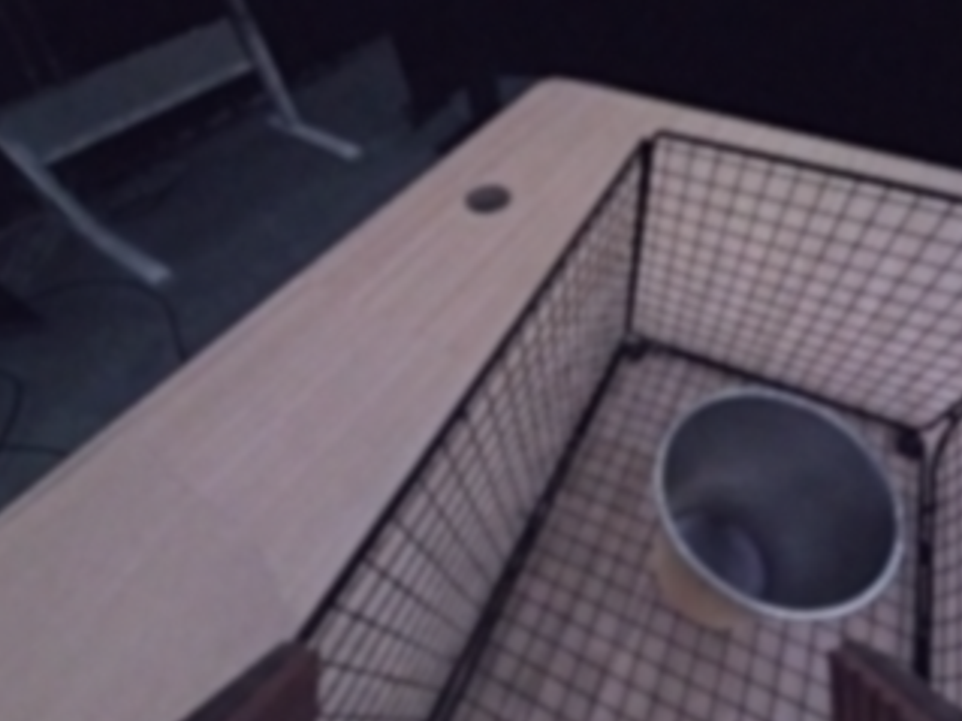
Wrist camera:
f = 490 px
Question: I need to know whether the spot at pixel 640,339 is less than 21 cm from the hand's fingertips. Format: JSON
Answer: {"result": false}

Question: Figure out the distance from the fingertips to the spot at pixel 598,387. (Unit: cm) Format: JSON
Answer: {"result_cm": 25.1}

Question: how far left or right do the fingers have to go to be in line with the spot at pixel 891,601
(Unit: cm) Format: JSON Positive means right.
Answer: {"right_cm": 17.1}

